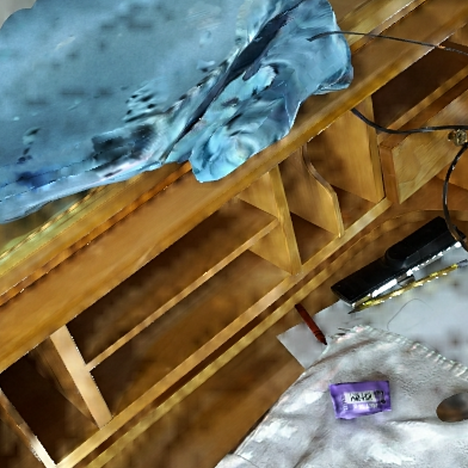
Set the gripper width for the purple snack packet: how wide is it? A rough figure will do.
4 cm
wondering how long the purple snack packet is
A rough figure will do.
7 cm
Along the viewing direction, how far away is the purple snack packet? A rough figure will do.
101 cm
Which one is closer to the lens, the silver spoon or the black case, in this image?
the silver spoon
